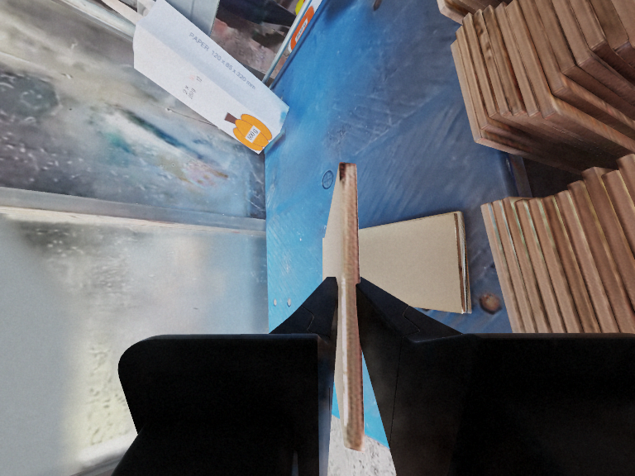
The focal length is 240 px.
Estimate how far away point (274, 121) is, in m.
0.610
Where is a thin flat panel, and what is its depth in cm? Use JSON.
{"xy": [352, 407], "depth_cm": 8.8}
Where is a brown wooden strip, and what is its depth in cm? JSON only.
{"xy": [566, 264], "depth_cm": 16.6}
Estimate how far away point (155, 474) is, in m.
0.030
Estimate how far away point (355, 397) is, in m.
0.088
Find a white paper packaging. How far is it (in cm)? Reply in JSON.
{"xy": [230, 83], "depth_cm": 56.1}
